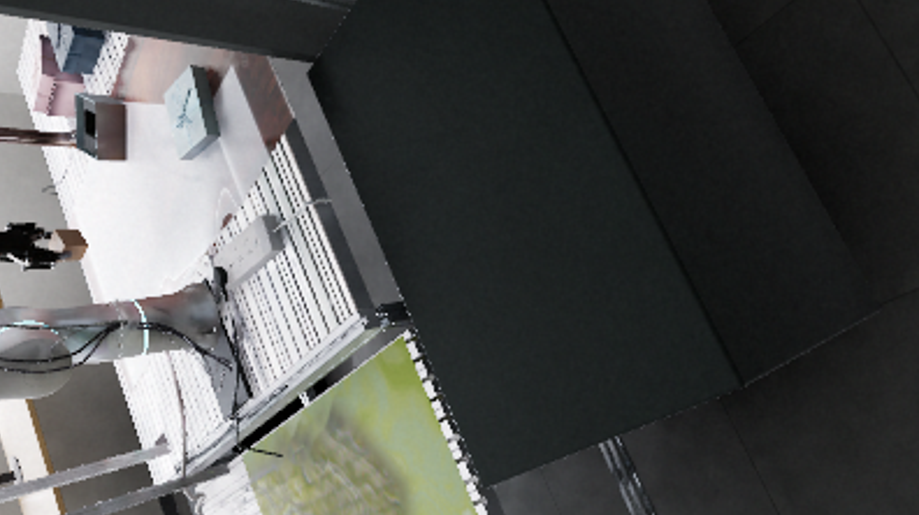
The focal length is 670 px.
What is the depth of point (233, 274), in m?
1.392
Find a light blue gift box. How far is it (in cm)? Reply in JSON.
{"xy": [110, 124], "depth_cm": 168.2}
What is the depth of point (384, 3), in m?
1.089
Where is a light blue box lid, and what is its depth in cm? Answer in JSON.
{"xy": [186, 105], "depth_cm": 140.9}
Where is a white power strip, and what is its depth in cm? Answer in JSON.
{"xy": [235, 258], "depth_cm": 137.4}
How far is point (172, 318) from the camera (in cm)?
142.9
